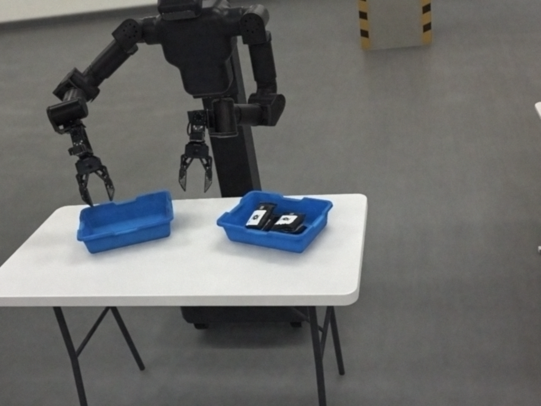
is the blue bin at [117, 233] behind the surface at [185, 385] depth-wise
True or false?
false
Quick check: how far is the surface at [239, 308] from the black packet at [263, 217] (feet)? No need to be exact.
3
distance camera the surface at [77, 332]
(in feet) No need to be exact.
10
